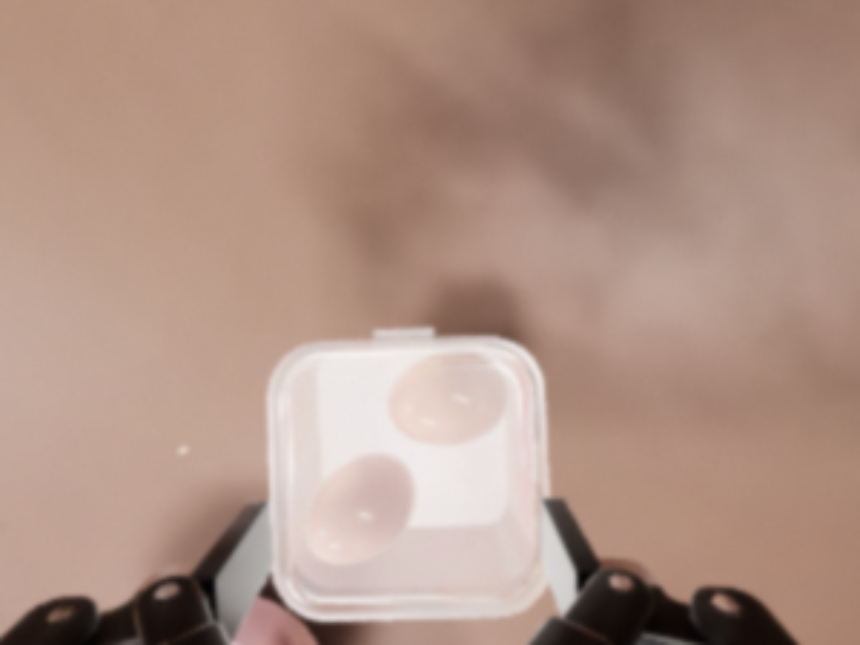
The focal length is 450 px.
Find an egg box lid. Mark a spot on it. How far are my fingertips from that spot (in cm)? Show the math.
Where the fingertips would meet: pixel (408, 513), depth ≈ 15.6 cm
Egg box lid: pixel (394, 448), depth ≈ 15.6 cm
Ahead = object depth - fingertip depth = 15.6 - 15.6 = 0.0 cm
Right of the fingertips ≈ -0.5 cm
Down from the fingertips ≈ -2.2 cm
Total distance = √(ahead² + right² + down²) = √(0.0² + (-0.5)² + (-2.2)²) = 2.3 cm
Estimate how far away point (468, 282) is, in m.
0.217
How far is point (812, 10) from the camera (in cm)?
20.3
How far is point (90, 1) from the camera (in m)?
0.207
